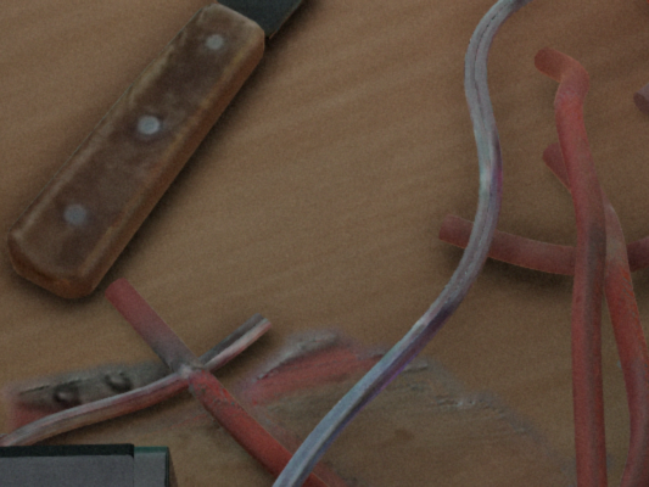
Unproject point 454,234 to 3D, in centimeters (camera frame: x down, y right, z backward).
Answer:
(-0.2, 3.4, -74.6)

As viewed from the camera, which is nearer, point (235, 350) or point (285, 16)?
point (235, 350)

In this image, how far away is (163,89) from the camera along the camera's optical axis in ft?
2.54

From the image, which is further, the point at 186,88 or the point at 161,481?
the point at 186,88

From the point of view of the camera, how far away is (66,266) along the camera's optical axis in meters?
0.74

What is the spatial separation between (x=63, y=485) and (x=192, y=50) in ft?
1.00

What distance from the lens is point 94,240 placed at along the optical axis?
29.46 inches

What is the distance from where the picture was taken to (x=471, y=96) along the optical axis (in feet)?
2.41

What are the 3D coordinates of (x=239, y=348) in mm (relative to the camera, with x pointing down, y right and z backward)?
(27, -22, -738)

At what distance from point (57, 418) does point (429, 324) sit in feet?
0.33

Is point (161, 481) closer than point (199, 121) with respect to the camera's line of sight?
Yes

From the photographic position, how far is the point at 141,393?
2.409 ft

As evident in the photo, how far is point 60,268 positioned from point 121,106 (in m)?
0.05

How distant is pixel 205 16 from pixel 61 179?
0.211 feet

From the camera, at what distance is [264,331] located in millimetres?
741

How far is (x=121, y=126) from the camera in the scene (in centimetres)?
76.7

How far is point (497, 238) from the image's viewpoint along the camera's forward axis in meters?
0.74
